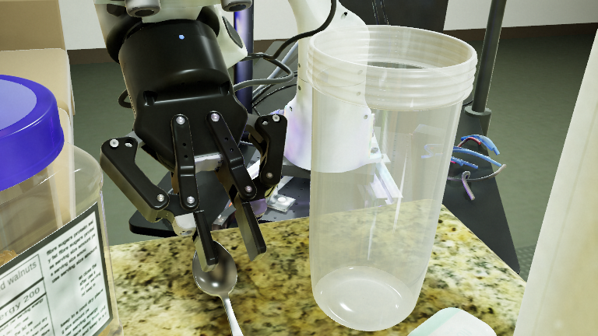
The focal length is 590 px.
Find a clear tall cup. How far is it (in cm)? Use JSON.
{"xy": [391, 125], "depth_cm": 31.9}
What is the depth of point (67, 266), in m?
0.30
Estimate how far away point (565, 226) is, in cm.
19.8
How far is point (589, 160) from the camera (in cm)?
18.2
